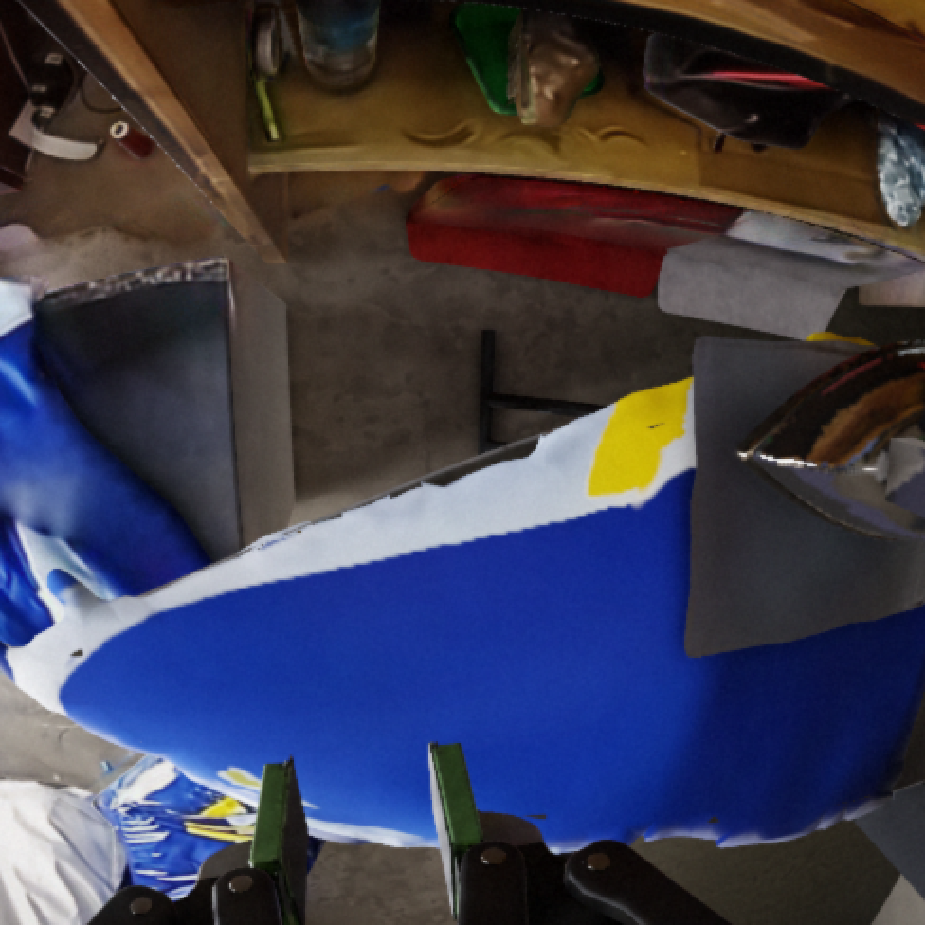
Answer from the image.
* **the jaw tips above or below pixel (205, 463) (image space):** Below
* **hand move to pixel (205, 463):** 11.0 cm left / 2.2 cm up / 35.3 cm forward
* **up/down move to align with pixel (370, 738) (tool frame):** 6.9 cm down
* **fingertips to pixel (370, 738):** 14.1 cm
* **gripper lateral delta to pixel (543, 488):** 7.8 cm right
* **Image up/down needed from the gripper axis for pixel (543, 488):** Up
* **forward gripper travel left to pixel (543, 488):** 12.2 cm
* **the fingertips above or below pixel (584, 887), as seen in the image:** Above
